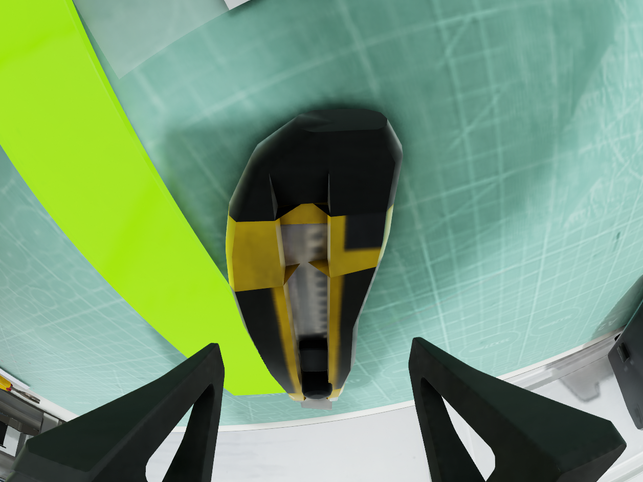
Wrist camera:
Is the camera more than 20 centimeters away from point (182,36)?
No

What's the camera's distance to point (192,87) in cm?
~7.2 centimeters

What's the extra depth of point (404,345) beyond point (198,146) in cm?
~8.2 centimeters

